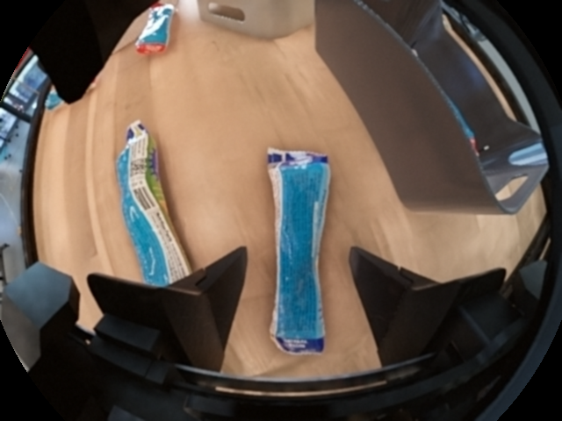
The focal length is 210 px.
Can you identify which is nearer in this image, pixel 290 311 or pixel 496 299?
pixel 496 299

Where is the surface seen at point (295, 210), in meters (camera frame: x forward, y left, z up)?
(0.112, -0.008, 0.000)

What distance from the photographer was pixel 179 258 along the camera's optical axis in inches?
4.56

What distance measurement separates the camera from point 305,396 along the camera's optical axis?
3.5 centimetres

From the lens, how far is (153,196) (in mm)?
114

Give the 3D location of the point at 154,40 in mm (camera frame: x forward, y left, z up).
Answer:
(133, 130, 173)

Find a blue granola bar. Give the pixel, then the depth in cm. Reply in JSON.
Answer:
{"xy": [296, 174], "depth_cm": 11.7}

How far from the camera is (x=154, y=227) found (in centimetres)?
11.2

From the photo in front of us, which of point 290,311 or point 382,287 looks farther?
point 290,311

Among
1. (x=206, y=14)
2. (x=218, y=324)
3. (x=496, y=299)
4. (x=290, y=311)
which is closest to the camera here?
(x=496, y=299)

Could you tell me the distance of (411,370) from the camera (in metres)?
0.041

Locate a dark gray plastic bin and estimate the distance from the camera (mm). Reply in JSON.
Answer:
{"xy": [471, 183], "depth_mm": 59}

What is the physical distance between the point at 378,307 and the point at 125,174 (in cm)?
16.3

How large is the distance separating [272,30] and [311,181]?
6.16 inches

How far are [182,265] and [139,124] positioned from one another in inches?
4.17

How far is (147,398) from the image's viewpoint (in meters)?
0.027

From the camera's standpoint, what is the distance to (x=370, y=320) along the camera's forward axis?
0.079 metres

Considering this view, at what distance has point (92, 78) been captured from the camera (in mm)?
8

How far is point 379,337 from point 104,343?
10.0 cm
